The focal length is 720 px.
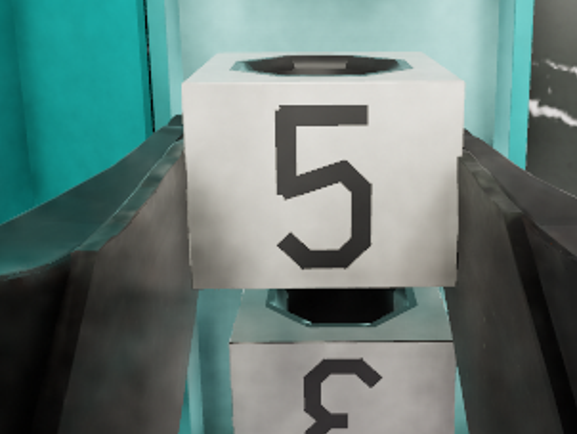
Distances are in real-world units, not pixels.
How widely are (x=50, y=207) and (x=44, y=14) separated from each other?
0.089m

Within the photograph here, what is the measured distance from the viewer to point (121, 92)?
0.535ft

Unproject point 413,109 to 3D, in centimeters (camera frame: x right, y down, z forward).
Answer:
(2.0, -1.8, 11.5)

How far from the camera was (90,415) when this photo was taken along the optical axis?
79mm

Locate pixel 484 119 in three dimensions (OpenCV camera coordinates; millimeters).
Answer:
(49, -25, 177)

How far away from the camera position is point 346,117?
4.56 inches

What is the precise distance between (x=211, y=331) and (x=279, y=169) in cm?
9.2

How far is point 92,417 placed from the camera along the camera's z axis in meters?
0.080

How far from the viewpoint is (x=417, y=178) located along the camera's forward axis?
11.9 cm

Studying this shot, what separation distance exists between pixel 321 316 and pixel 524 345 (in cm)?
9.8

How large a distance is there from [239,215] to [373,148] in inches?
0.99

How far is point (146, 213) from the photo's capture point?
0.096 metres

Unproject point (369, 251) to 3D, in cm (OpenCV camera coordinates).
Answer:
(1.4, 0.6, 12.3)

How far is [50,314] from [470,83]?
5.10 inches

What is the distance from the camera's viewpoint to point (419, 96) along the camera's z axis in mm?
114

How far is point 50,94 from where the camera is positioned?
17.2 cm

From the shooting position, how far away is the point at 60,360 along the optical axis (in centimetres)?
7.3
